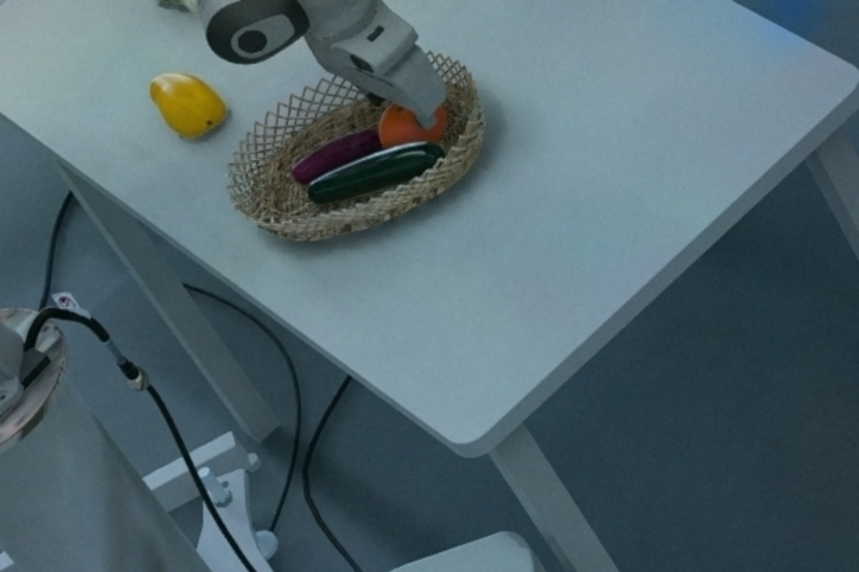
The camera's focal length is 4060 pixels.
The real width of the yellow papaya at (194,113) is roughly 0.07 meters.
A straight line from the yellow papaya at (194,113) to the brown wicker basket at (368,209) would be 0.37 meters long.
In this image, the depth of the green cucumber at (359,176) is roughly 4.49 meters.
